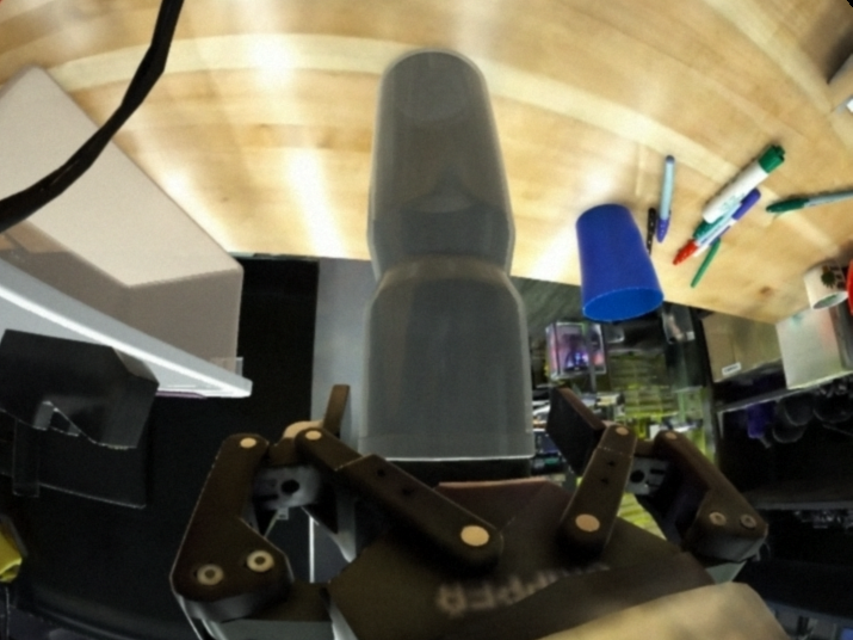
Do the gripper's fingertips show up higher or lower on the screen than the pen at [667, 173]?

lower

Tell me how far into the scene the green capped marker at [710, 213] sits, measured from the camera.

28.4 cm

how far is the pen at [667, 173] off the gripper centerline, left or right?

21.4 cm to the right

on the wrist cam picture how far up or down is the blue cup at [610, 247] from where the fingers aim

6.0 cm up

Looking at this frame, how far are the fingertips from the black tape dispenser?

26.6 cm

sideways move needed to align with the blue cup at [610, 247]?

17.2 cm to the right

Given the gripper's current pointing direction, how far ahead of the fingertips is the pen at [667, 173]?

12.6 cm

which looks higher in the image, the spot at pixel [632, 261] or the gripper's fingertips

the spot at pixel [632, 261]

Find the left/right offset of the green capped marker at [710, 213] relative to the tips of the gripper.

29.5 cm to the right

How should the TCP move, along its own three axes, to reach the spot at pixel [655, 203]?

23.9 cm to the right, then 10.8 cm up, then 17.3 cm forward

